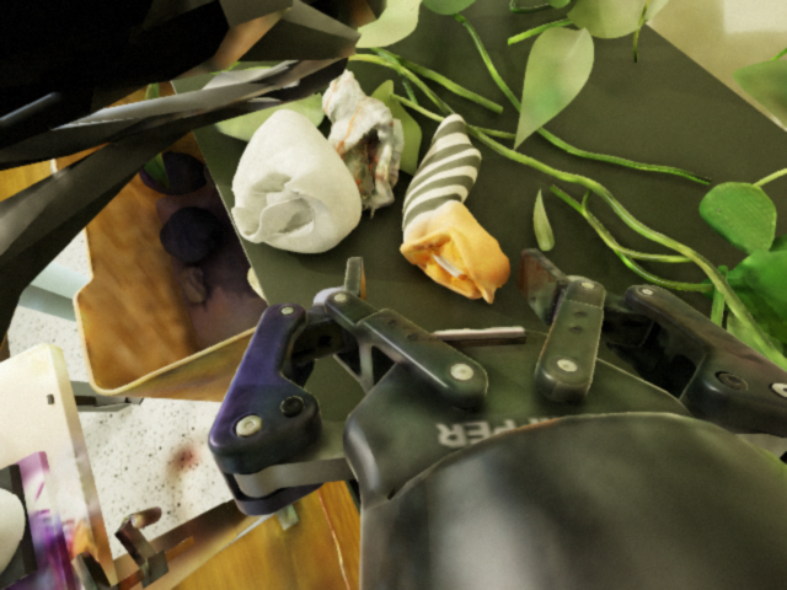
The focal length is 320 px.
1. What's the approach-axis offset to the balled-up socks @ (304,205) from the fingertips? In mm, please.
About 22 mm
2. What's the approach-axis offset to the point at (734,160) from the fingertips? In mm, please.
About 77 mm
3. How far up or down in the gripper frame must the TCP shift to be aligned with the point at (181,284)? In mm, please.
Down by 113 mm
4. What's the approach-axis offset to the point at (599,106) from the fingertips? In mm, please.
About 124 mm
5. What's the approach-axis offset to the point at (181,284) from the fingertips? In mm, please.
About 196 mm
